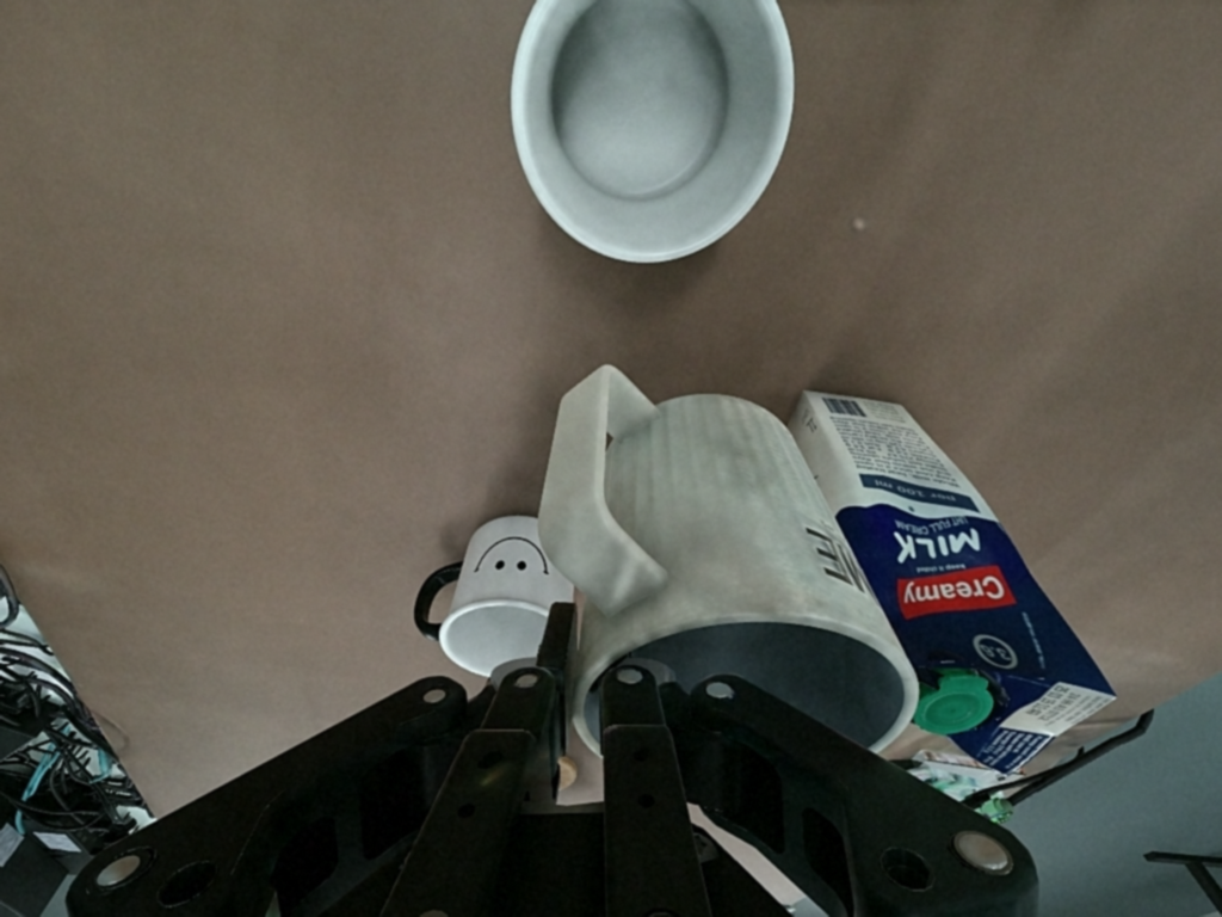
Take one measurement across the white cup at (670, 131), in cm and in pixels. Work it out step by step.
True span ≈ 9.7 cm
Edge pixels: (513, 131), (788, 131)
Apparent span = 788 - 513 = 275 px
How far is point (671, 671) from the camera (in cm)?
12.3
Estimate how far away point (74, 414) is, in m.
0.353
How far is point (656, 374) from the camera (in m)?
0.339
